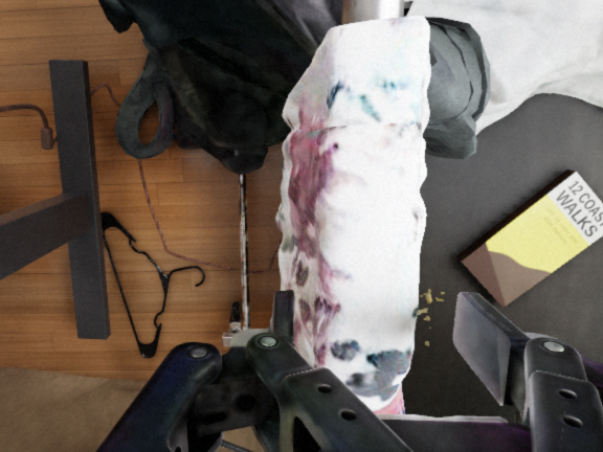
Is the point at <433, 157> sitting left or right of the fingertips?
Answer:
right
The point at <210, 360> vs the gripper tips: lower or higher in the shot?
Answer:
lower
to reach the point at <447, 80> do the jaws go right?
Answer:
yes
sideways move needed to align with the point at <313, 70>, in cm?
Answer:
left by 2.4 cm
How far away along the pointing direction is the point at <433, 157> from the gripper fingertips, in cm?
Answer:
41.4 cm
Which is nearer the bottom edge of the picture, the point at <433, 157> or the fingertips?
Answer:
the fingertips
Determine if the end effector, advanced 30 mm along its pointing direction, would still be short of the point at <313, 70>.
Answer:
no
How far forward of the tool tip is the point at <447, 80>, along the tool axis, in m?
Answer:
0.146 m
